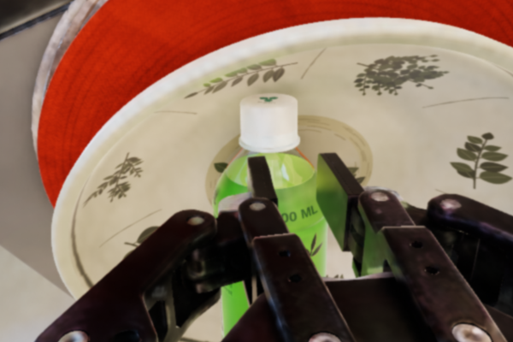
Input: how wide the white bottle cap at (261,109) is?
Output: 1.1 inches.
Input: How much distance separates the camera from the white bottle cap at (261,109)?
Output: 8.4 inches.
